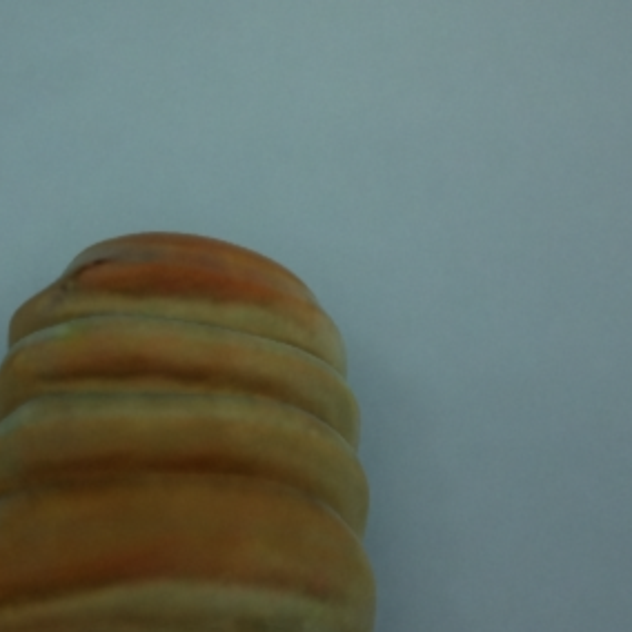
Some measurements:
sensor-to-long bread seen at [130, 417] distance (metres): 0.172
depth of pixel [96, 615] (metres): 0.156
lens-to-pixel [199, 272] distance (metres): 0.195
pixel [101, 443] depth estimate (metres): 0.171
pixel [216, 285] observed depth (metres): 0.193
measured depth of pixel [348, 426] (metres): 0.196
pixel [297, 457] camera depth (metres): 0.177
